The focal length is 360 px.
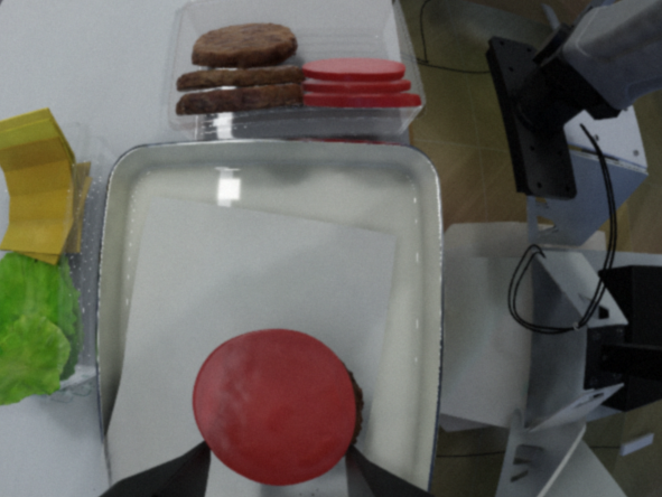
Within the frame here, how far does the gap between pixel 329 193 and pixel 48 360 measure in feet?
0.807

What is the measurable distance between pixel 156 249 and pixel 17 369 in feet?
0.473

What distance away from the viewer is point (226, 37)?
0.252m

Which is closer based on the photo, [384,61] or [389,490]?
[389,490]

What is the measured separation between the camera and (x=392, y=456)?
0.247 metres

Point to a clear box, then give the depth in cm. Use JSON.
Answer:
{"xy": [96, 199], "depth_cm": 21.5}

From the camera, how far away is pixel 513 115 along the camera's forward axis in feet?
1.061

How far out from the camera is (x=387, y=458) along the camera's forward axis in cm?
24.6

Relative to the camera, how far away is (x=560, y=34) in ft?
0.684

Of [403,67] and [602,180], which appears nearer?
[403,67]

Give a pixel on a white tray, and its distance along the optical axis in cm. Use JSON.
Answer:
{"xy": [400, 207], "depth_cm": 27.8}

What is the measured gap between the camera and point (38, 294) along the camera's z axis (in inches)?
8.29

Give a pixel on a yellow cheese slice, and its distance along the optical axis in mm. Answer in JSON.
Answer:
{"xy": [3, 139], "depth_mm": 183}

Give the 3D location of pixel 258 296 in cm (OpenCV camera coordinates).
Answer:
(-5.4, 3.5, 25.7)

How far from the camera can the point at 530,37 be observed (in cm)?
134.6

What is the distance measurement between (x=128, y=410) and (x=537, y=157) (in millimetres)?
436

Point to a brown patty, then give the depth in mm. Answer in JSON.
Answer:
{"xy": [212, 46], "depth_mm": 241}

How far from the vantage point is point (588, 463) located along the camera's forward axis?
387 mm

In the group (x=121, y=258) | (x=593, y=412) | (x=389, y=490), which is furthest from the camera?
(x=593, y=412)

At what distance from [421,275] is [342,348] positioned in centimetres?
8.2

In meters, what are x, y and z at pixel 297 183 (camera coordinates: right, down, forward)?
(-0.026, -0.052, 0.275)
